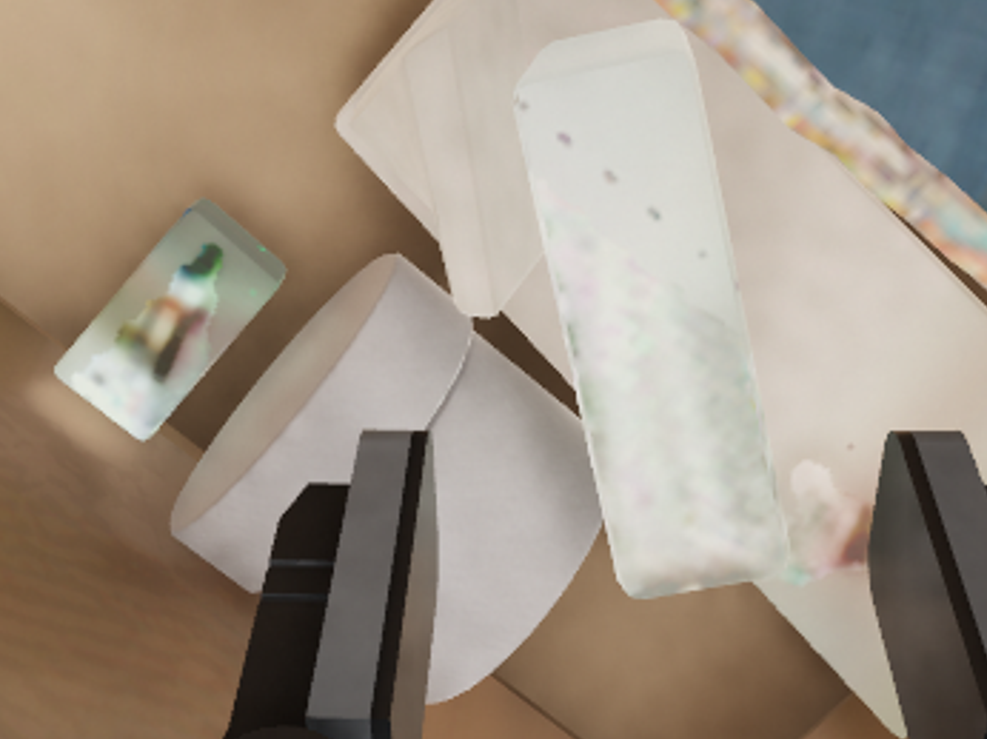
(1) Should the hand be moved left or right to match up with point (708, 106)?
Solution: Easy: right.
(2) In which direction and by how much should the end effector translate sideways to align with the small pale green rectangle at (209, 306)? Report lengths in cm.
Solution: About 6.7 cm left.
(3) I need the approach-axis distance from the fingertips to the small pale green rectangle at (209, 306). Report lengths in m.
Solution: I'd say 0.087 m.
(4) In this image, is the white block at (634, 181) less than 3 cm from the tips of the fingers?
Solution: no
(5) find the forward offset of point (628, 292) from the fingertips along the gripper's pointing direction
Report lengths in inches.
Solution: Point (628, 292): 1.4 in.
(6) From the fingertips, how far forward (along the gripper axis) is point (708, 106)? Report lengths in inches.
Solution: Looks like 3.5 in.
